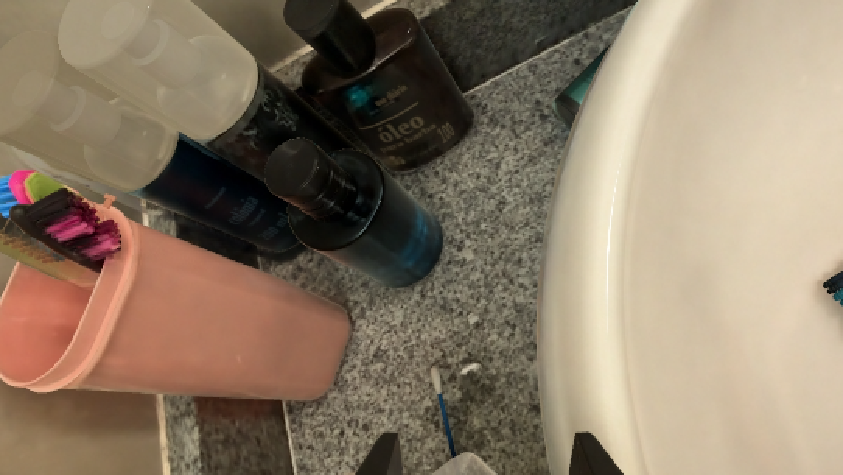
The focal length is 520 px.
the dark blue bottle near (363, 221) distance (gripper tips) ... 151 millimetres
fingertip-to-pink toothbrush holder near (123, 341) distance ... 147 millimetres
